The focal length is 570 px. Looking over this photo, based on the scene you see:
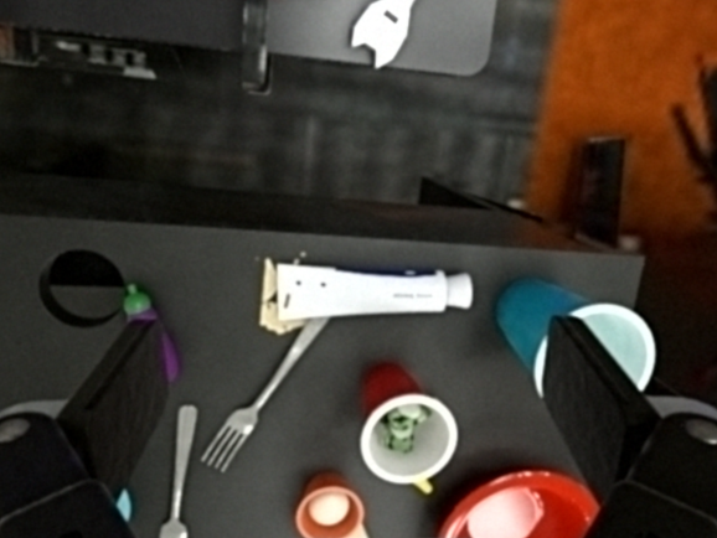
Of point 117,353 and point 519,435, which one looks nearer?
point 117,353

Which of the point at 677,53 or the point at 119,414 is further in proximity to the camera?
the point at 677,53

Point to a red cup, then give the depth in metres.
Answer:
[382, 461], 0.482 metres

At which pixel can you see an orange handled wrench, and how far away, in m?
(378,26), 0.451 m

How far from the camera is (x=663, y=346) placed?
4.870 feet

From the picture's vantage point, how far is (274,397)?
1.799 ft

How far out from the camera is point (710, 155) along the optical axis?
4.446ft

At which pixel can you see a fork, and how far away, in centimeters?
[246, 422], 54.7 centimeters

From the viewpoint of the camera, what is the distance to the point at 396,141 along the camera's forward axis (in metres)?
1.238

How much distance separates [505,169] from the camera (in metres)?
1.291

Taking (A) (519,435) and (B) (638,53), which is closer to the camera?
(A) (519,435)

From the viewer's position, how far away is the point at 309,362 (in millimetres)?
543

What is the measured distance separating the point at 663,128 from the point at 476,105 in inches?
17.98

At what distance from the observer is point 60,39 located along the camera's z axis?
107.5 centimetres

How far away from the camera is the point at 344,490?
539 mm

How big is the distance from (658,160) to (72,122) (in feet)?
4.287

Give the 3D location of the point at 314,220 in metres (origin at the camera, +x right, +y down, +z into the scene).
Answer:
(-0.050, -0.055, 0.632)

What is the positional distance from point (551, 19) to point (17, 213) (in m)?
1.136

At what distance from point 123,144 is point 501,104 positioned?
2.683 ft

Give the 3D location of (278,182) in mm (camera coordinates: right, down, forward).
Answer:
(-175, -188, 1225)
